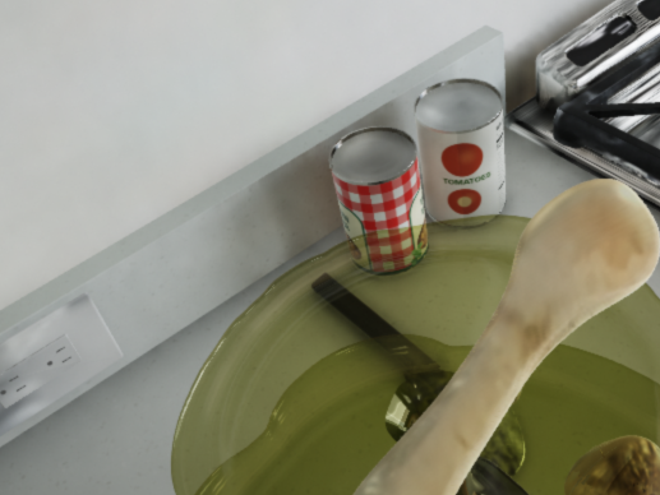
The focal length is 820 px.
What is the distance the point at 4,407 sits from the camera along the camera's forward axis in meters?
0.638

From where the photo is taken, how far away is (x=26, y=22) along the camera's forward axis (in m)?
0.525

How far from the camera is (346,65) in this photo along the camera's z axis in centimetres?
70.5

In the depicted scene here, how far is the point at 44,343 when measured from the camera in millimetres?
631

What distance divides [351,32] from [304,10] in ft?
0.184

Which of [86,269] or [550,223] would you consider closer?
[550,223]

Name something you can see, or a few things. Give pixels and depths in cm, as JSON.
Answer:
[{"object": "white can", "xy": [465, 112], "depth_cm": 68.1}, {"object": "wooden spoon", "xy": [419, 482], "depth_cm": 31.1}]

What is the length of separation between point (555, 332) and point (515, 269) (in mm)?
41

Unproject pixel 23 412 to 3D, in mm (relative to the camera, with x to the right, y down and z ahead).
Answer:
(-241, 130, 653)

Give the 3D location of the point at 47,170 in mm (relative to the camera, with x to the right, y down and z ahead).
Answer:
(-200, -55, 587)

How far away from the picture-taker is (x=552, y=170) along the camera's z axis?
0.774m

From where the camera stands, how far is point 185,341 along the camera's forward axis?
70.4 cm

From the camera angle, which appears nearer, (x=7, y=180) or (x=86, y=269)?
(x=7, y=180)

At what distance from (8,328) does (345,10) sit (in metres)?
0.361

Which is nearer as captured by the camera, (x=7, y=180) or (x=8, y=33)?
(x=8, y=33)

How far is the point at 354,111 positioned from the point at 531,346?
0.416 m

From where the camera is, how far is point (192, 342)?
27.61 inches

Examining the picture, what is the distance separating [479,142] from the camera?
0.672 m
